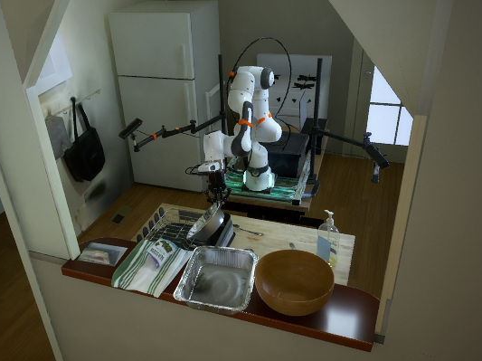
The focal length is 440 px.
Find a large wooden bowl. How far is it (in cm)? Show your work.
Pixel: (275, 281)
Edges: (255, 282), (334, 282)
Size in pixels = 334 - 255 = 79 px
True size ≈ 27.9 cm
Distance = focal length × true size / size in pixels = 440 × 27.9 / 79 = 155.4 cm
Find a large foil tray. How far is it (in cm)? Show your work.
Pixel: (216, 272)
Edges: (183, 272), (253, 285)
Size in pixels = √((253 - 183)² + (285 - 272)²) = 71 px
True size ≈ 26.3 cm
Distance = focal length × true size / size in pixels = 440 × 26.3 / 71 = 163.0 cm
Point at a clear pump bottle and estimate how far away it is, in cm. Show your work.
Pixel: (326, 248)
Edges: (316, 244), (338, 246)
Size in pixels = √((338 - 316)² + (246 - 244)²) = 22 px
True size ≈ 9.7 cm
Distance = focal length × true size / size in pixels = 440 × 9.7 / 22 = 194.0 cm
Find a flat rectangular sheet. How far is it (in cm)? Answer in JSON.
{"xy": [103, 258], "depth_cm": 187.1}
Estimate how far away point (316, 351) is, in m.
1.593
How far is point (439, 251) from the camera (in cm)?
122.5
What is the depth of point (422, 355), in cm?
142.3
